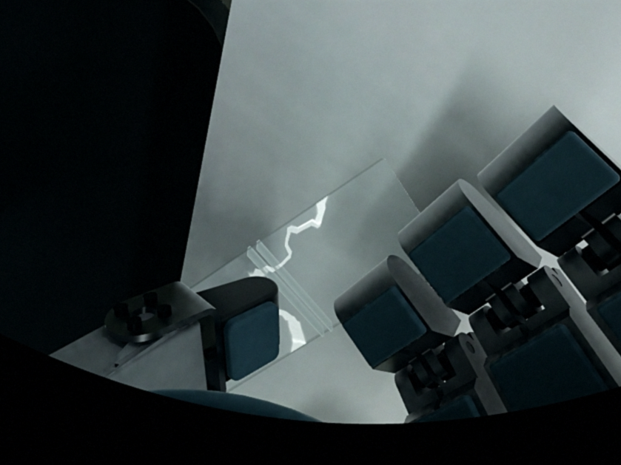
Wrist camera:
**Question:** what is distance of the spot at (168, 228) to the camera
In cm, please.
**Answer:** about 53.7 cm

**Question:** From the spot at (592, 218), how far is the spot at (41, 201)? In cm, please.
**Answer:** about 55.0 cm

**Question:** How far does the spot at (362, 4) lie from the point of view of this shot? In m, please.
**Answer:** about 0.127 m

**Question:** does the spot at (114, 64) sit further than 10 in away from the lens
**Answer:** yes

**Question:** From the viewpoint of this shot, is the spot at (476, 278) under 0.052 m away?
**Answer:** no

